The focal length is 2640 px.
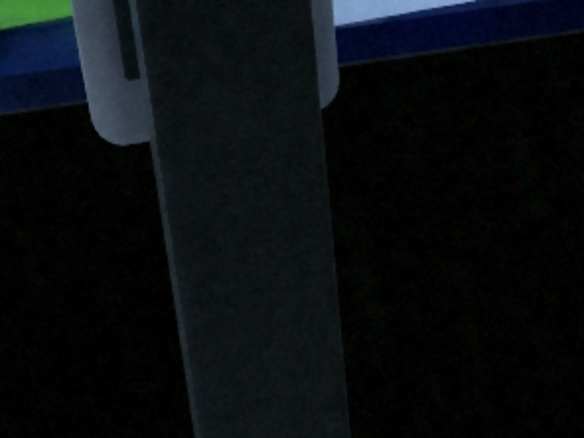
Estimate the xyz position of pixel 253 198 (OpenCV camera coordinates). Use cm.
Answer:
(-2.4, -1.3, 163.8)

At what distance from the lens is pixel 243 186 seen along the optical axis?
163.0 cm

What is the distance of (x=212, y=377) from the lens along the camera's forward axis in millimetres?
1740

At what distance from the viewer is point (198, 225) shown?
1.645 m

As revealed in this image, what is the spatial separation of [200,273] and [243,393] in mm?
119

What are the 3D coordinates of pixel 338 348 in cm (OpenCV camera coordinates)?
(3.1, 8.5, 174.4)

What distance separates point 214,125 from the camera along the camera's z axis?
1.591m

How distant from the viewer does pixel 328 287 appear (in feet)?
5.587

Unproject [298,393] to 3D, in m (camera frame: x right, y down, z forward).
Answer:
(0.005, 0.117, 1.766)

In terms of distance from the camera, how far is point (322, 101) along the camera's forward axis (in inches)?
69.97

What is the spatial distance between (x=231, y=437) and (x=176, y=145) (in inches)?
10.59

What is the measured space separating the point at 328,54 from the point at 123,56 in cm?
14.5

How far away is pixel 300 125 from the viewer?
160.4cm

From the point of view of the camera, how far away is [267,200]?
5.385 feet

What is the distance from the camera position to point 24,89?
6.686 feet
